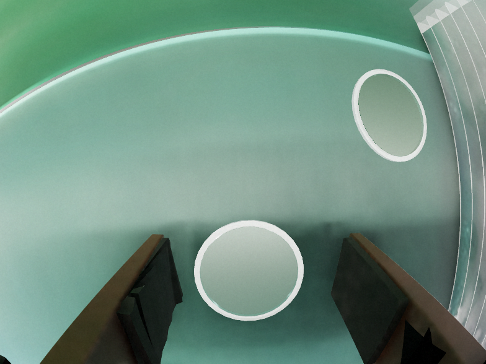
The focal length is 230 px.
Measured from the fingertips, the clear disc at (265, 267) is 0.7 inches away.
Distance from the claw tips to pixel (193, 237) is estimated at 1.3 inches.
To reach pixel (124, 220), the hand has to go left.
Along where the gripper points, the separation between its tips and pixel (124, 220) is 0.8 inches.
